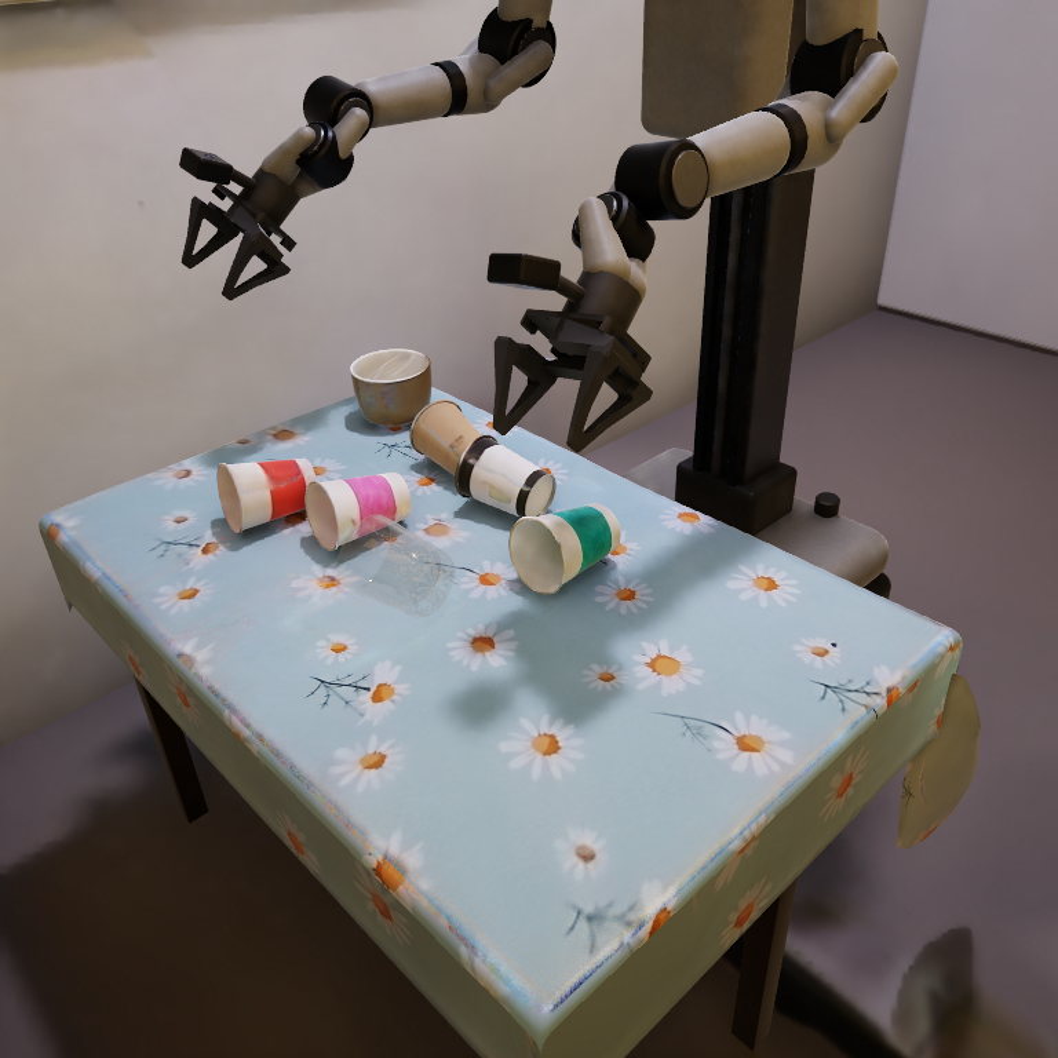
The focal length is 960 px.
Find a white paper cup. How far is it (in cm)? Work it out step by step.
Location: (493, 463)
Edges: (458, 460), (555, 493)
Size in the image = √((555 - 458)² + (493 - 460)²) = 102 px
True size ≈ 11.2 cm
Depth = focal length · true size / size in the image = 960 · 11.2 / 102 = 105.4 cm
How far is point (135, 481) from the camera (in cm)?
115.0
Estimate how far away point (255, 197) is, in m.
1.104
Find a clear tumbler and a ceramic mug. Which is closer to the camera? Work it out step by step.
Clear tumbler: at (387, 564), depth ≈ 88.7 cm
Ceramic mug: at (404, 386), depth ≈ 120.9 cm
Depths: 88.7 < 120.9
Answer: clear tumbler
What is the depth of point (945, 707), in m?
0.928
